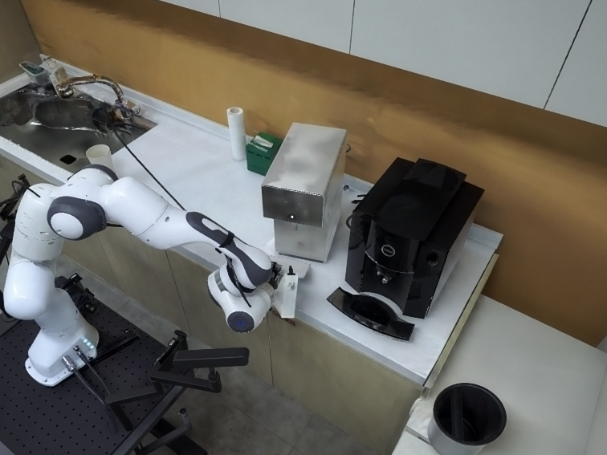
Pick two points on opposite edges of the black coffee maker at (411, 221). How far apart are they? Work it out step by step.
Actual size ≈ 43.6 cm
Endpoints: (376, 293), (441, 163)
Size in the image = √((441 - 376)² + (293 - 163)²) = 145 px
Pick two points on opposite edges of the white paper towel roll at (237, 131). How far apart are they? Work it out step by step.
Actual size ≈ 22.3 cm
Endpoints: (234, 106), (241, 161)
Size in the image = √((241 - 234)² + (161 - 106)²) = 55 px
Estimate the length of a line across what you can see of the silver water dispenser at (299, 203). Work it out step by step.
Actual size ≈ 43.6 cm
Endpoints: (292, 257), (311, 124)
Size in the image = √((311 - 292)² + (257 - 124)²) = 134 px
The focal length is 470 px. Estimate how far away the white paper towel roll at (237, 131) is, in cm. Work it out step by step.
Depth = focal length × actual size / size in the image = 470 × 22.3 / 55 = 190.6 cm
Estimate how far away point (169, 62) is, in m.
2.03
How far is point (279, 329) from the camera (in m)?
1.68
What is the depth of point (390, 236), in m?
1.23
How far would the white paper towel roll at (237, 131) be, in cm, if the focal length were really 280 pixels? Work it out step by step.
Depth = focal length × actual size / size in the image = 280 × 22.3 / 55 = 113.5 cm
